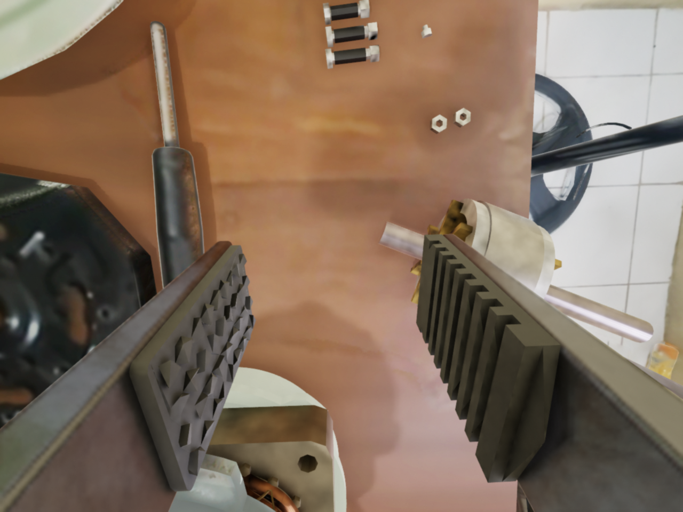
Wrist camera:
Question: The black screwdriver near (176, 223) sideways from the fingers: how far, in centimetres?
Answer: 6.9 centimetres left.

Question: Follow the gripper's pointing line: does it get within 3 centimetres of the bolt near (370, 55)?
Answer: No.

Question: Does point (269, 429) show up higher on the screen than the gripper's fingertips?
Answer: No.

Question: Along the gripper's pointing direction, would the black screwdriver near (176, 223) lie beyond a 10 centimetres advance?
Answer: No.

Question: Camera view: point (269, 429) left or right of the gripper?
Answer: Left.

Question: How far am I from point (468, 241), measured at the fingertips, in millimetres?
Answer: Approx. 58 millimetres.

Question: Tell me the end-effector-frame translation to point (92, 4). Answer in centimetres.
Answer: 8.5 centimetres left, then 7.5 centimetres up, then 7.3 centimetres forward.

